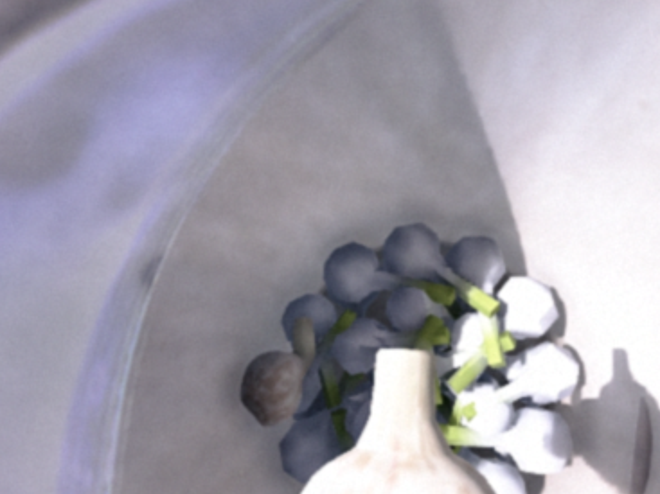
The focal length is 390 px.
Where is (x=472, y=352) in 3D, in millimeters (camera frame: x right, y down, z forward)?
(102, 75, 255)

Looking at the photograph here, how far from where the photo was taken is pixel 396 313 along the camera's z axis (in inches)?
10.90

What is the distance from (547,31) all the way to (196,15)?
0.097 metres

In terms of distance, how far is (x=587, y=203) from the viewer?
0.163 m

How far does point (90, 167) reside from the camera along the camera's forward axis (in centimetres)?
14.3

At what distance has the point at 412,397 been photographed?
0.224 ft

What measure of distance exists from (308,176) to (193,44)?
9.4 cm

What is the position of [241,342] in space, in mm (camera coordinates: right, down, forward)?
(-53, 66, 283)

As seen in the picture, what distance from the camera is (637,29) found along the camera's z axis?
88 mm

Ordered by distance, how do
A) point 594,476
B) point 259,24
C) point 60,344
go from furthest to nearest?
point 594,476
point 60,344
point 259,24

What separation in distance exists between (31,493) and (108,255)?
0.084 meters

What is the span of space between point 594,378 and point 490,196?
0.492ft

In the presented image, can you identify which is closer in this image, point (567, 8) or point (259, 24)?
point (567, 8)

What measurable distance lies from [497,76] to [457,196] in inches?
4.68

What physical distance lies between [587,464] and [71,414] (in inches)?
11.09

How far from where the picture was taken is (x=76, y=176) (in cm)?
14.2

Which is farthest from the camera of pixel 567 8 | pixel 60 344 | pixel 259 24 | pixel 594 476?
pixel 594 476

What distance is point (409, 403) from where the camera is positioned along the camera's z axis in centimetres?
6.8

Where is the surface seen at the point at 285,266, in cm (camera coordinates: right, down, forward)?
(-2.5, 1.5, 28.9)

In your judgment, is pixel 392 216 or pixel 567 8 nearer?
pixel 567 8

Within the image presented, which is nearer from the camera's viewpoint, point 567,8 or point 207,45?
point 567,8

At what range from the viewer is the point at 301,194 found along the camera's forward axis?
0.739ft

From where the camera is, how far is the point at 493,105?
144mm
